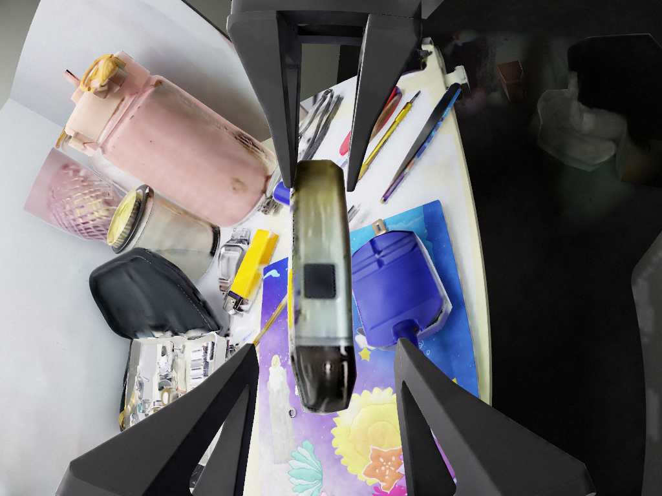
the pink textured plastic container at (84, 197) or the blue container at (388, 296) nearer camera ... The blue container.
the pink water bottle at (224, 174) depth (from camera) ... 0.276 metres.
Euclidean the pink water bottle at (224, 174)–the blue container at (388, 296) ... 0.186 metres.
